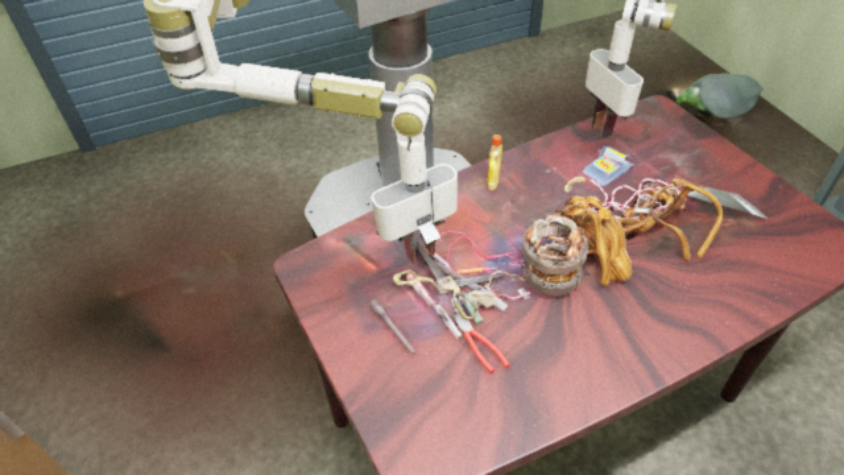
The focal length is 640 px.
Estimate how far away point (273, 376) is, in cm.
205.3
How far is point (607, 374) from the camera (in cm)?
121.6
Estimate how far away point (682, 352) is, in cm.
124.3
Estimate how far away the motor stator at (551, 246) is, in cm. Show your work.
True size ≈ 12.9 cm
Edge pixels: (524, 257), (584, 234)
Size in the image = √((584 − 524)² + (257 − 234)²) = 64 px
Depth = focal length × true size / size in the image = 640 × 12.9 / 64 = 129.0 cm
